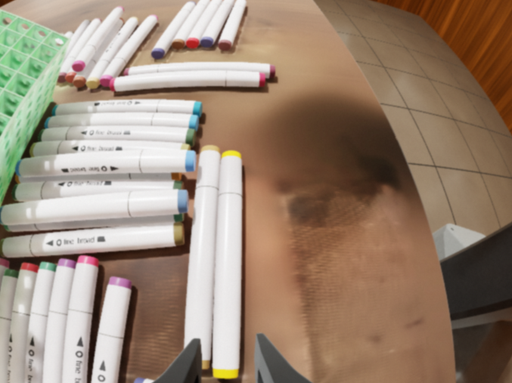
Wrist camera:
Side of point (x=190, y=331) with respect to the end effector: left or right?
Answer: Left.
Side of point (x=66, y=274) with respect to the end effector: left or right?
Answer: Left.
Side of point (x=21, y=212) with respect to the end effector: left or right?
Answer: Left.
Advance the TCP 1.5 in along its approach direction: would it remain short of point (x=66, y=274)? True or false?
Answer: true
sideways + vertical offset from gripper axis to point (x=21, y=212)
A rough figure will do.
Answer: Move 15 cm left and 4 cm up.
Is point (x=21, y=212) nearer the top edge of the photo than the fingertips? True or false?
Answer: True.
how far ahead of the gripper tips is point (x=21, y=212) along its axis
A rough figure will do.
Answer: 7 cm from the fingertips.
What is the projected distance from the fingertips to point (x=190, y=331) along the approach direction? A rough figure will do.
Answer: Around 4 cm forward.
